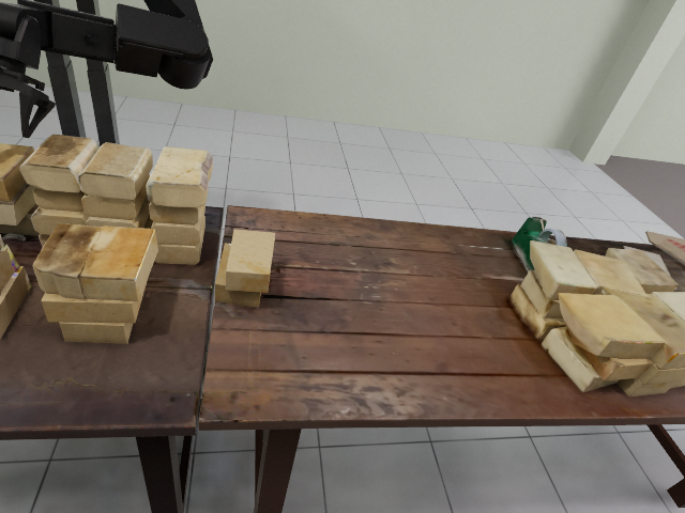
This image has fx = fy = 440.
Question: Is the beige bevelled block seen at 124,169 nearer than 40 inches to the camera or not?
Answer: yes

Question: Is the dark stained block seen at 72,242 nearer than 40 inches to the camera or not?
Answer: yes

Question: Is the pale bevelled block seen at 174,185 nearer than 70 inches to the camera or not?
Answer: yes

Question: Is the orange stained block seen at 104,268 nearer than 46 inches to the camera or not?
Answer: yes

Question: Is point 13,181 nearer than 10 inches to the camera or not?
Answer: no

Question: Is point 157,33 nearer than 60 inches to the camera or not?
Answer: yes

